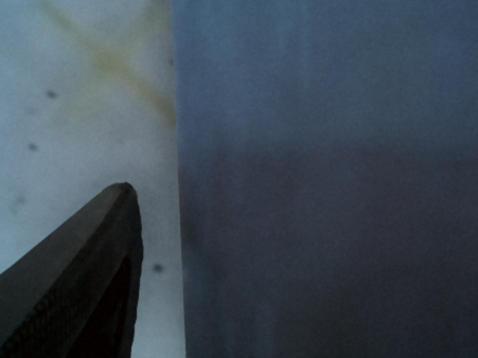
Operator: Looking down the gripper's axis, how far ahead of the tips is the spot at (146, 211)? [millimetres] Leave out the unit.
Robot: 13
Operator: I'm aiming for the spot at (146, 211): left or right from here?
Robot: left
